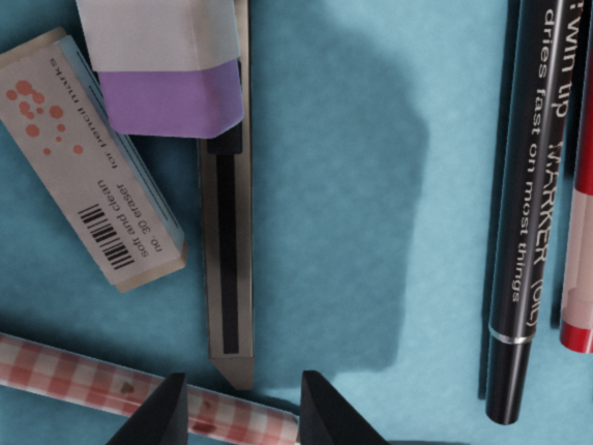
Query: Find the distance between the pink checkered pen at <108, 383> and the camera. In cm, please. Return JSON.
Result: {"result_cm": 13.2}
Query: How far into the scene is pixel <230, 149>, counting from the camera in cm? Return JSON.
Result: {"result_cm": 11.3}
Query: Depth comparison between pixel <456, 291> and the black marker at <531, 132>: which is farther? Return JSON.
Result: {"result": "pixel <456, 291>"}
